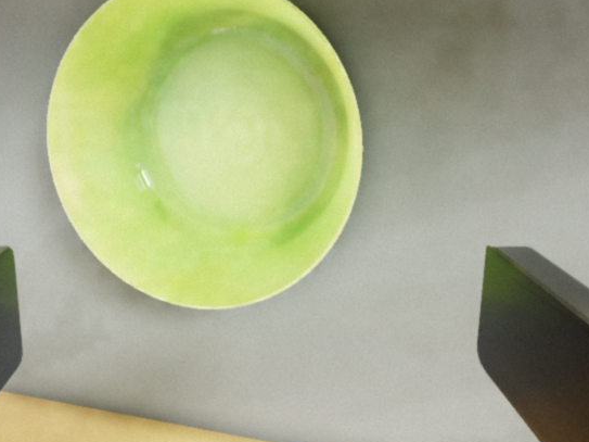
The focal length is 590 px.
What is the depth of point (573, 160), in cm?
21.9
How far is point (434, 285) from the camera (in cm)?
24.2
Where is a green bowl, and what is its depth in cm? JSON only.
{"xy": [257, 117], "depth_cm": 25.0}
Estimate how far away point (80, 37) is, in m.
0.22
